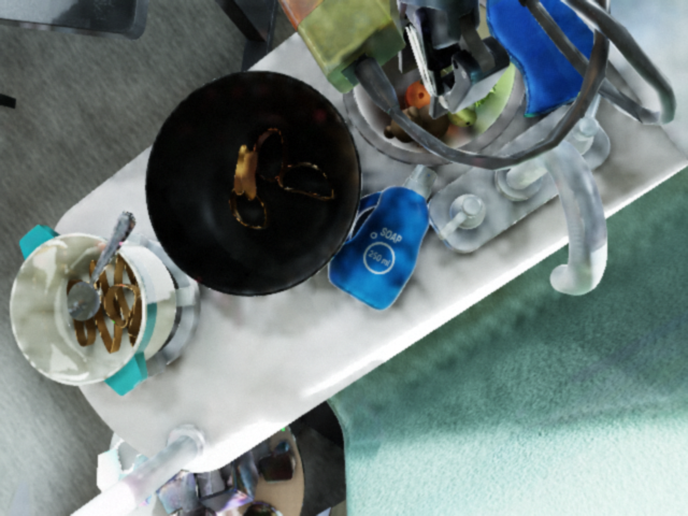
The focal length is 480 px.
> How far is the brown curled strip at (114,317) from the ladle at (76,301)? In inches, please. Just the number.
1.7
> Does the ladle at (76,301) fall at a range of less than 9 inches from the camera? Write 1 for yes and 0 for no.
0
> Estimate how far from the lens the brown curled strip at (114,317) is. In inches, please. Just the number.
16.8
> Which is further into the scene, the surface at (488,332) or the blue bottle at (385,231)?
surface at (488,332)
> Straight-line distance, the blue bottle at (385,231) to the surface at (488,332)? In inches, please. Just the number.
20.1
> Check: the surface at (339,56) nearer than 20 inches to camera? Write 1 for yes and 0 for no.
1
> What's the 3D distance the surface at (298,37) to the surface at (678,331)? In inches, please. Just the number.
22.3
